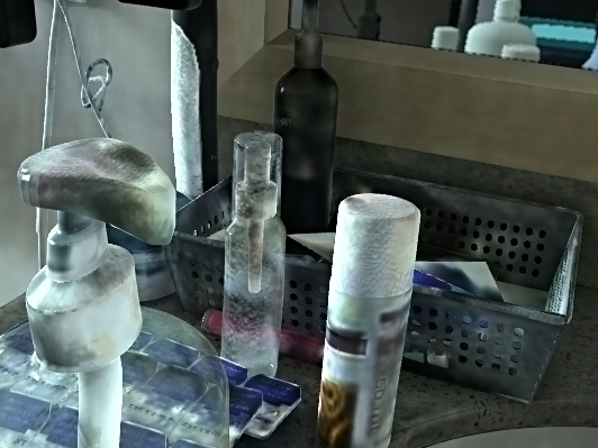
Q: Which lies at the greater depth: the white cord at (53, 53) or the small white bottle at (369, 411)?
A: The white cord.
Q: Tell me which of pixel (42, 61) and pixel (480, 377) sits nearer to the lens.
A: Pixel (480, 377).
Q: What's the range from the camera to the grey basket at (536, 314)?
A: 13.9 in.
